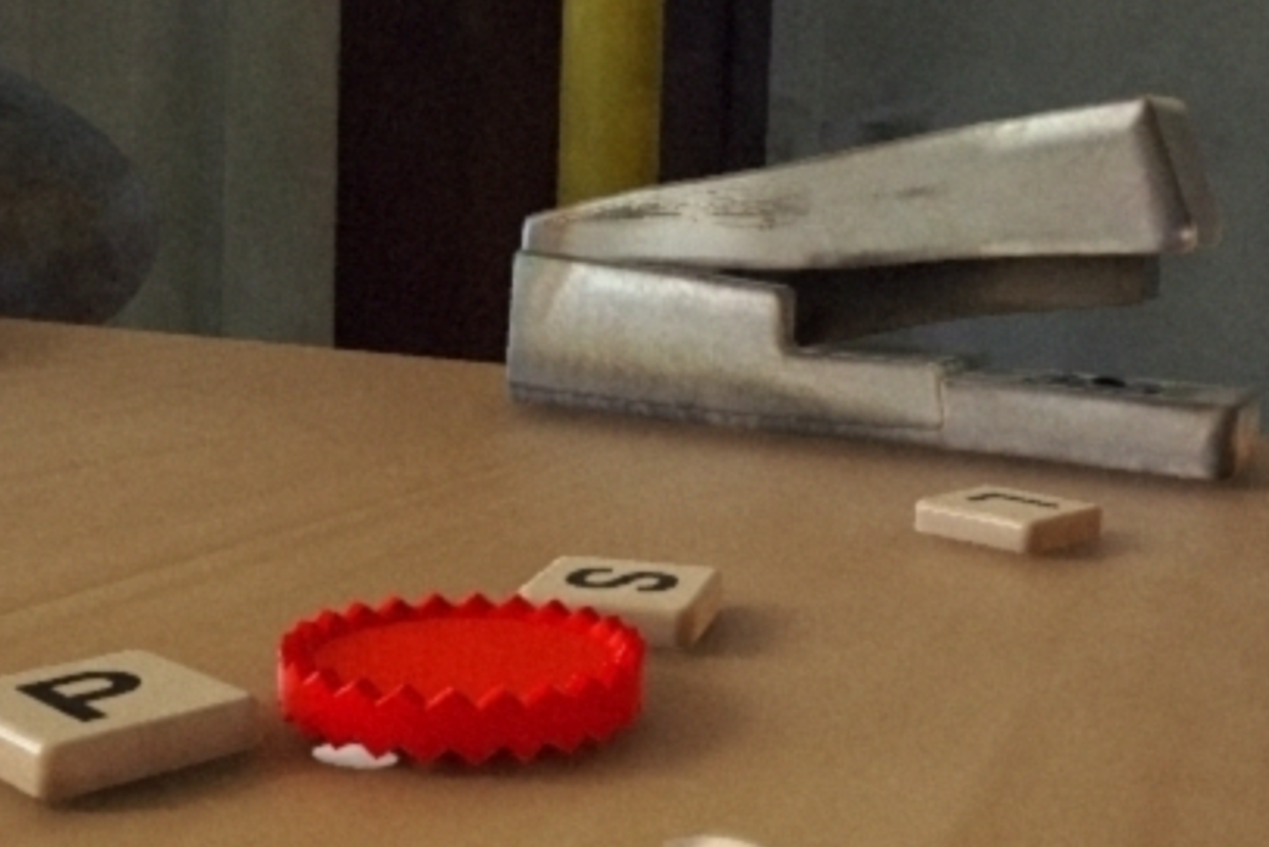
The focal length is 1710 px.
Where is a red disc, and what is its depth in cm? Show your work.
Location: (504, 661)
Edges: (281, 667), (643, 687)
Apparent size = √((643 - 281)² + (687 - 667)²) = 363 px
Actual size ≈ 3.0 cm
Distance from the camera = focal length × actual size / apparent size = 1710 × 3.0 / 363 = 14.1 cm
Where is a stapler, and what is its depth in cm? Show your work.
Location: (604, 326)
Edges: (527, 218), (1159, 285)
Apparent size = √((1159 - 527)² + (285 - 218)²) = 636 px
Actual size ≈ 11.7 cm
Distance from the camera = focal length × actual size / apparent size = 1710 × 11.7 / 636 = 31.5 cm
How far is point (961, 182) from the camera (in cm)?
29.0
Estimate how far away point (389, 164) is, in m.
1.234
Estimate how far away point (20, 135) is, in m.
0.484
